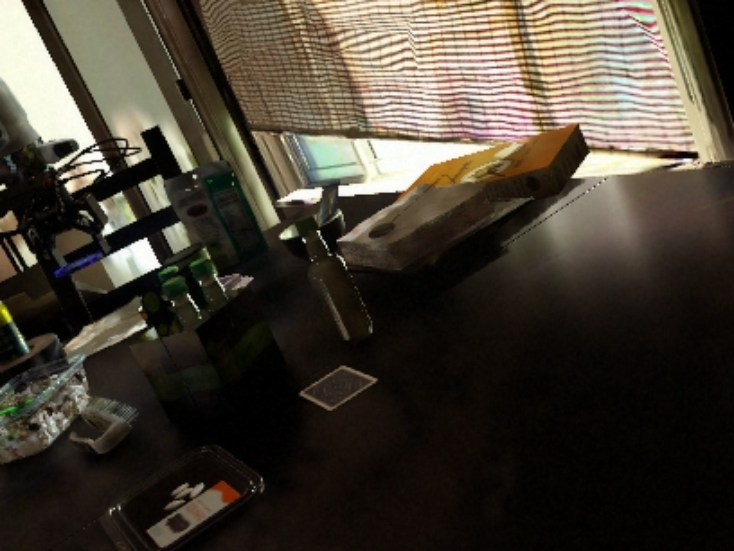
Q1. Compared with the surface at 141,442, is the surface at 373,207 farther from the camera? Write 1 for yes and 0 for no.
A1. 1

Q2. Does the camera see the surface at 385,470 at a greater distance than the crumpled paper at 114,335? Write 1 for yes and 0 for no.
A2. 0

Q3. Give me the direct distance from the crumpled paper at 114,335 to the surface at 385,470. I need it in meters.
A3. 0.93

Q4. How do the surface at 135,431 and the surface at 554,132 compare, which is closer to the camera?
A4. surface at 135,431

Q5. Of the surface at 53,227 and the surface at 412,526, which sits deeper in the scene?
A5. surface at 53,227

Q6. What's the spatial distance between the surface at 53,227 and the surface at 373,207 in meters?
A6. 0.60

